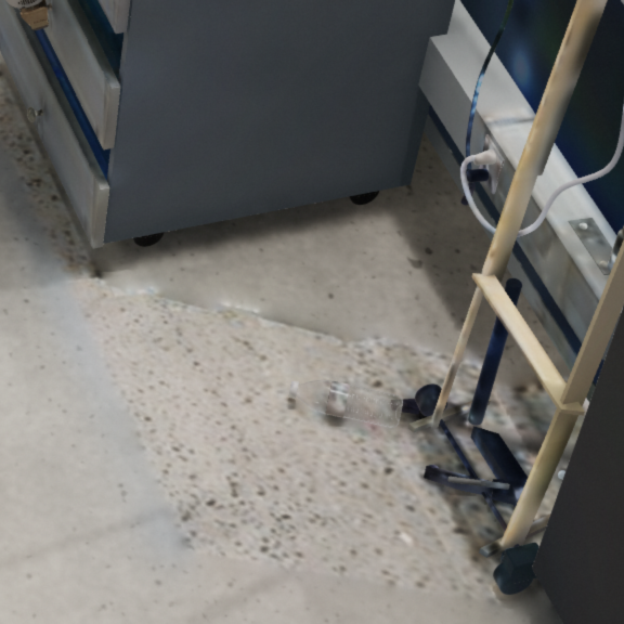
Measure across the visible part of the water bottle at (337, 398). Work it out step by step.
Real span ~ 19.2 cm
Opposite edges: (290, 388), (400, 413)
Span in the image = sqrt((400 - 290)**2 + (413 - 388)**2) = 113 px
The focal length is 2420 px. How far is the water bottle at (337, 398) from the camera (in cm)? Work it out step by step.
Depth = focal length * real span / span in the image = 2420 * 19.2 / 113 = 411.2 cm
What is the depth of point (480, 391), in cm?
410.6
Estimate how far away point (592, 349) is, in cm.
367.5
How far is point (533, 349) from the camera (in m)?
3.825
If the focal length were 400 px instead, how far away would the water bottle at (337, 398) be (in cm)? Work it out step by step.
Depth = focal length * real span / span in the image = 400 * 19.2 / 113 = 68.0 cm
